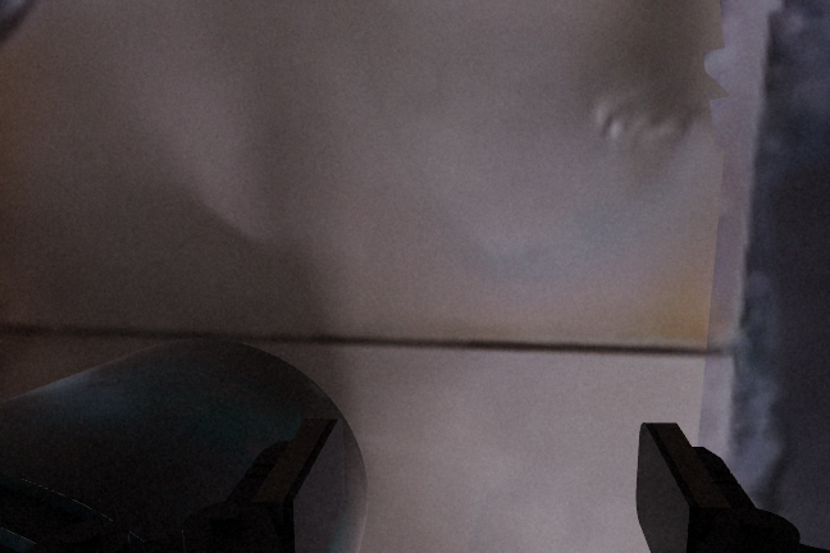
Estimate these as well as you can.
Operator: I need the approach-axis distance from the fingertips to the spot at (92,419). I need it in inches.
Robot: About 8.1 in.
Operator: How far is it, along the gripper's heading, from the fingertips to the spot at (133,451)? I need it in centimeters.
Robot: About 18.7 cm.
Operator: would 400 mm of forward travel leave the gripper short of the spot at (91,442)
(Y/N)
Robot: N.
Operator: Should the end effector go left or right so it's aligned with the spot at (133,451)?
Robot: Left.
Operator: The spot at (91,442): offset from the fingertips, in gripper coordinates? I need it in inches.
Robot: Left 7.5 in, down 3.1 in, forward 7.1 in.
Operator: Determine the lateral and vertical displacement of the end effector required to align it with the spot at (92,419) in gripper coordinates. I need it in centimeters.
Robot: Left 20.3 cm, down 7.7 cm.
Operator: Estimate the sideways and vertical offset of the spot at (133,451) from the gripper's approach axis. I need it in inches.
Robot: Left 6.8 in, down 3.4 in.
